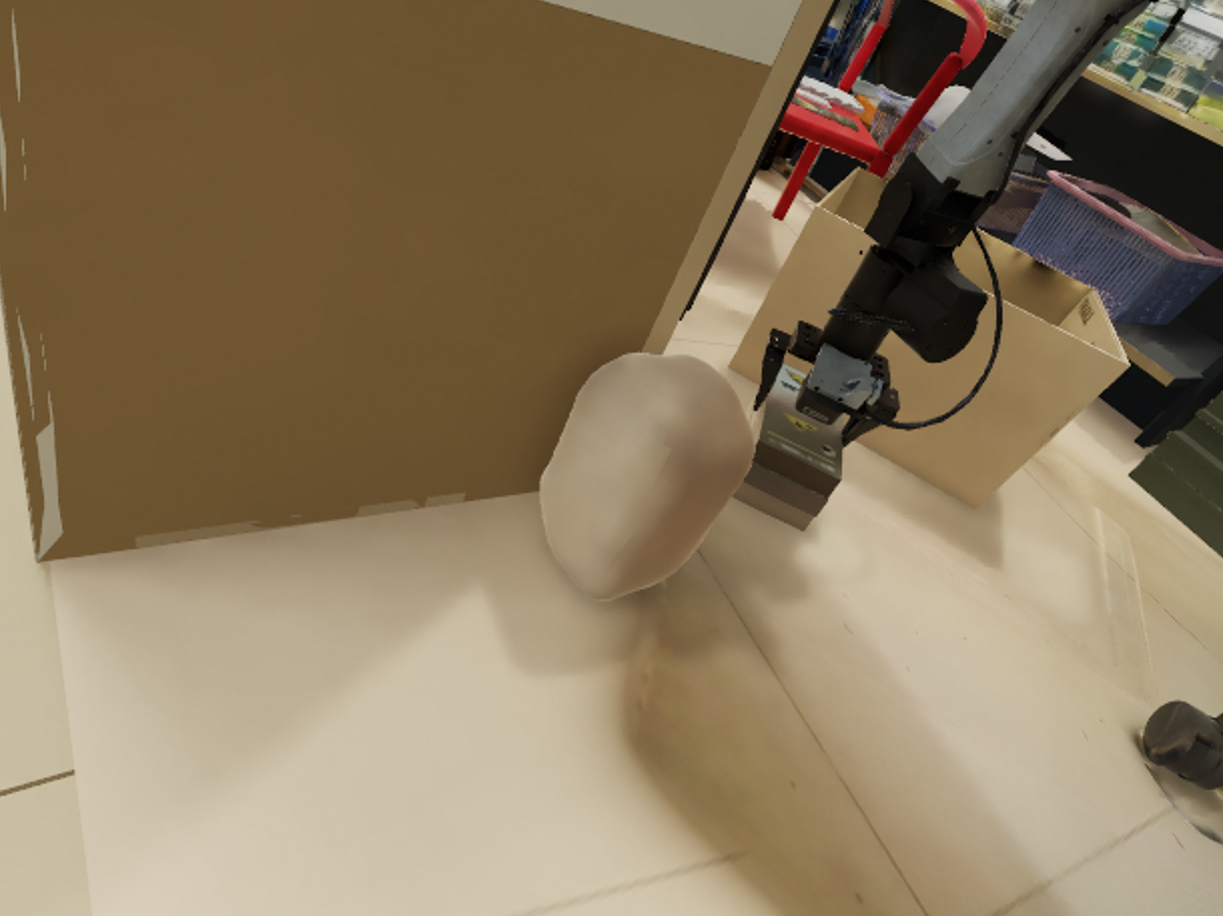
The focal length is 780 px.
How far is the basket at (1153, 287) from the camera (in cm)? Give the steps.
Physical span ≈ 31.4 cm
Edges: (1034, 208), (1191, 300)
Span in the image = √((1191 − 1034)² + (300 − 208)²) = 182 px
Distance from the camera = focal length × physical span ÷ span in the image = 780 × 31.4 ÷ 182 = 134.6 cm
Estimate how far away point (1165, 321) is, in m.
1.426
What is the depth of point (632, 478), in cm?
55.8
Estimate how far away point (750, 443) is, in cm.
58.2
